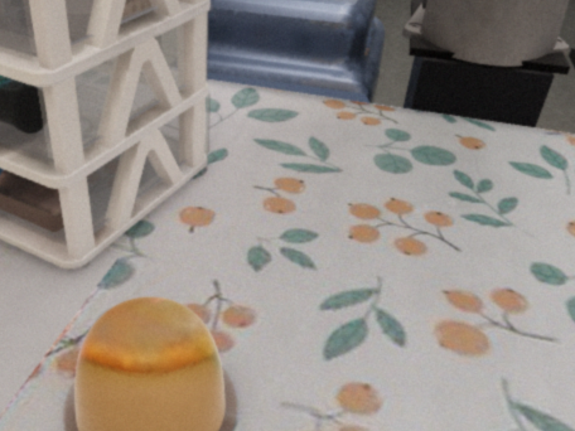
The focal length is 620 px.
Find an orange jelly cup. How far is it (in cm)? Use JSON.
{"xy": [173, 413], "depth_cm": 26.3}
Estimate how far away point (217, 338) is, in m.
0.345
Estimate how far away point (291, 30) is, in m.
0.763
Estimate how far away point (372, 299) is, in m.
0.375
